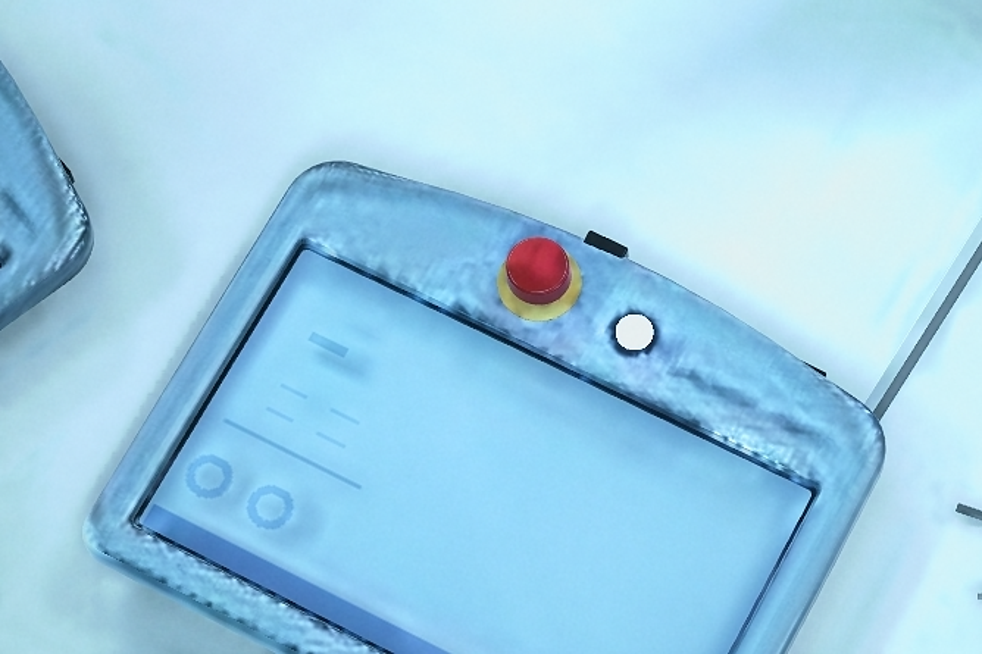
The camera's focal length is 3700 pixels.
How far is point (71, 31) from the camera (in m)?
1.814
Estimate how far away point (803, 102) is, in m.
1.780
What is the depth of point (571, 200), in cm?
176.3
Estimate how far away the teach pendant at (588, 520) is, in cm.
169.8
